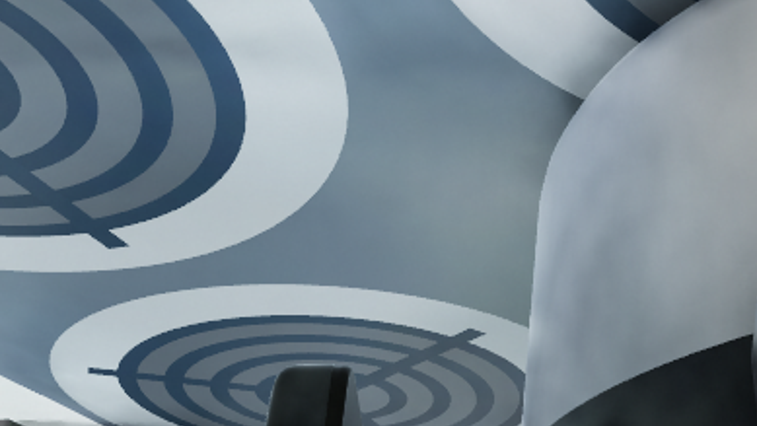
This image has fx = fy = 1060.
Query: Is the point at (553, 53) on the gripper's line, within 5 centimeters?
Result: Yes
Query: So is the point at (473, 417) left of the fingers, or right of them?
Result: That's left.
